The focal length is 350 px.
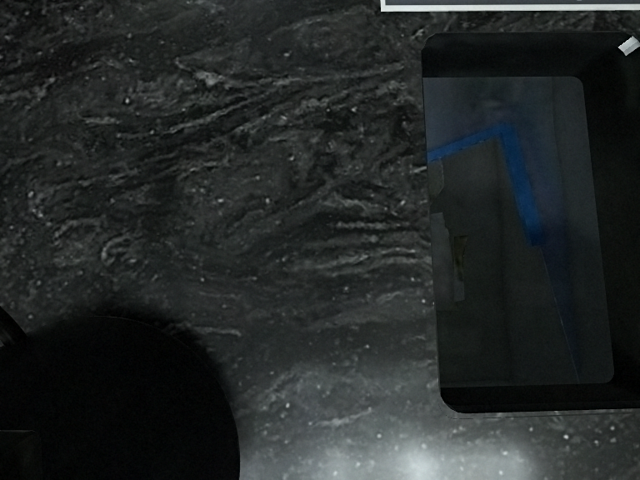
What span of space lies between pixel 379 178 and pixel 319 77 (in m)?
0.074

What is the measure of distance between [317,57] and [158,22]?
0.102 m

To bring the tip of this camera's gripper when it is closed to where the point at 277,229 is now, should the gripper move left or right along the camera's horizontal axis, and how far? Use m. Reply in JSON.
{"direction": "left", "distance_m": 0.029}

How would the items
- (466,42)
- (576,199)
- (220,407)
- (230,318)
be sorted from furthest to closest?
1. (576,199)
2. (466,42)
3. (230,318)
4. (220,407)

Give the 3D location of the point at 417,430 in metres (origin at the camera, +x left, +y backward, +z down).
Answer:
(-0.054, -0.198, 0.107)

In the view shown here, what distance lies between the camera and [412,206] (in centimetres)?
21.1

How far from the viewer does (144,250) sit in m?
0.206

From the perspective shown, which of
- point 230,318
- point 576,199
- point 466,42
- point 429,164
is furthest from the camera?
point 429,164

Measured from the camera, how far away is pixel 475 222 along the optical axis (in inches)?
24.33

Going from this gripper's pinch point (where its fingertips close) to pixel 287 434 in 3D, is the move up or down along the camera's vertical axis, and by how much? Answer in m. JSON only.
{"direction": "down", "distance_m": 0.072}

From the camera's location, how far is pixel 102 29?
220 mm

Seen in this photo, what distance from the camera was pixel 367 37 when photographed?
8.77 inches

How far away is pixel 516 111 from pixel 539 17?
291mm

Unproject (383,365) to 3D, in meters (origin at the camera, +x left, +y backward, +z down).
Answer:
(-0.036, -0.201, 0.072)

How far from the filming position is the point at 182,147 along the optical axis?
0.698ft

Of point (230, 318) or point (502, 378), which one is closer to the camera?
point (230, 318)

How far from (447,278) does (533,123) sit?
0.799 feet

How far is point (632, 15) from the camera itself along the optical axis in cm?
22.8

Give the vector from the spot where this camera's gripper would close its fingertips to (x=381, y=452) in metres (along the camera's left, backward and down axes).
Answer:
(-0.031, -0.133, 0.082)

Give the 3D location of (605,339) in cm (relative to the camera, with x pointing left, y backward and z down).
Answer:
(-33.3, -41.1, 11.6)

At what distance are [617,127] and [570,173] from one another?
0.245 m

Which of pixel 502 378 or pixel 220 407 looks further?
pixel 502 378

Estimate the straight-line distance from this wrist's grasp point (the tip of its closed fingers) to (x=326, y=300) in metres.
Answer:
0.142

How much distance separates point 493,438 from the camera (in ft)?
0.649

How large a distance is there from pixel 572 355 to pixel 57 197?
56.4 cm

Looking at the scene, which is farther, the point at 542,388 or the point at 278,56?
the point at 542,388

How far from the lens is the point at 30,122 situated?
0.698ft
